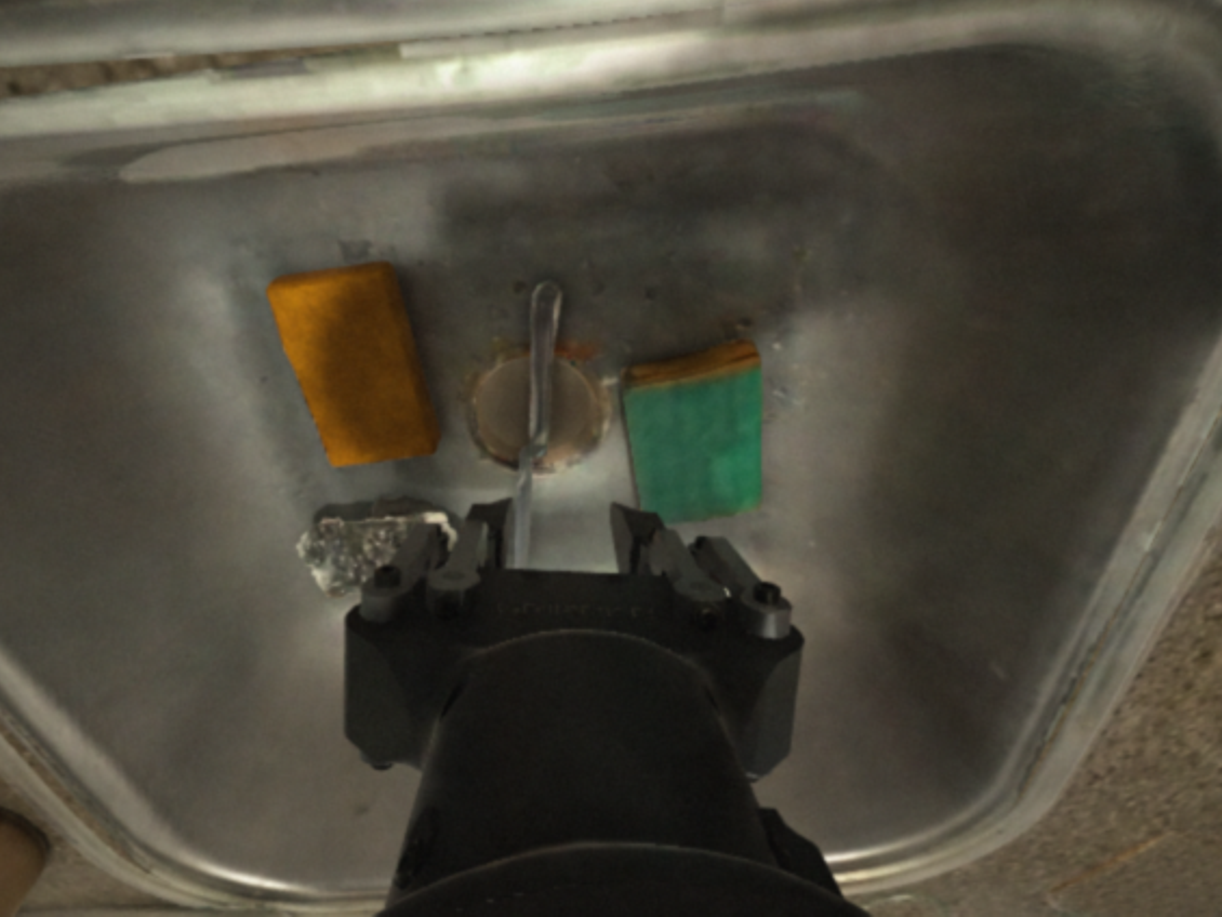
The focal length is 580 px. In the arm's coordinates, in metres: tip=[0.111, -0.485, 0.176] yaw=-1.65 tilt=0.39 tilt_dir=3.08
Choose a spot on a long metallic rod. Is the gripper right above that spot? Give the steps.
Long metallic rod: at (543, 327)
Going straight down, the gripper lands at: (560, 369)
Offset right in the picture ≈ -0.010 m
Offset up in the picture ≈ 0.035 m
Picture right, in the arm's axes = (cos(yaw), sin(yaw)) = (cos(-1.65), sin(-1.65)) = (-0.079, -0.997)
Picture up, in the arm's axes = (-sin(yaw), cos(yaw)) = (0.997, -0.079)
Move = offset right × picture right + offset up × picture up = -0.010 × (-0.079, -0.997) + 0.035 × (0.997, -0.079) = (0.036, 0.007) m
New position = tip + move = (0.111, -0.485) + (0.036, 0.007) = (0.147, -0.478) m
Length of the move = √(0.036² + 0.007²) = 0.037 m
Lined up (within 0.02 m)? 0.037 ≥ 0.02, so no
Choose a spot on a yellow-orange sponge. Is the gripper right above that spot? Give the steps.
Yellow-orange sponge: at (336, 353)
Going straight down, the gripper lands at: (560, 369)
Offset right in the picture ≈ -0.116 m
Offset up in the picture ≈ 0.018 m
Picture right, in the arm's axes = (cos(yaw), sin(yaw)) = (cos(-1.65), sin(-1.65)) = (-0.079, -0.997)
Picture up, in the arm's axes = (-sin(yaw), cos(yaw)) = (0.997, -0.079)
Move = offset right × picture right + offset up × picture up = -0.116 × (-0.079, -0.997) + 0.018 × (0.997, -0.079) = (0.027, 0.114) m
New position = tip + move = (0.111, -0.485) + (0.027, 0.114) = (0.138, -0.371) m
Length of the move = √(0.027² + 0.114²) = 0.117 m
Lined up (within 0.02 m)? 0.117 ≥ 0.02, so no
